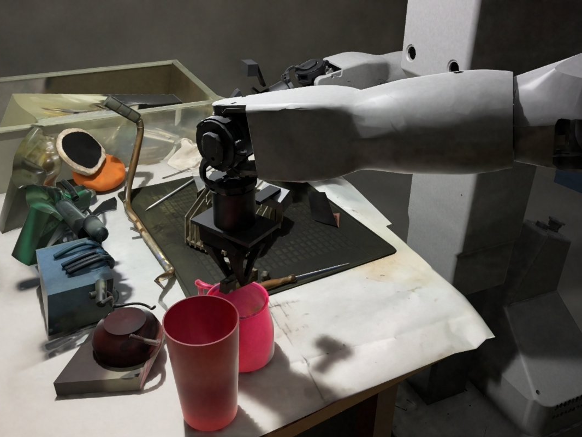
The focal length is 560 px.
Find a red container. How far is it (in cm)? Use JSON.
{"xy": [194, 339], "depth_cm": 76.7}
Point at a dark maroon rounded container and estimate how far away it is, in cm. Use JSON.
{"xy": [129, 343], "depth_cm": 81.8}
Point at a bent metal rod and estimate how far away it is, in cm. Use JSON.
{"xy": [111, 105], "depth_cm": 124.0}
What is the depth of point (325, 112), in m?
0.590
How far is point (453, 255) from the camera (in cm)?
114.8
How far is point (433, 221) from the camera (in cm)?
118.8
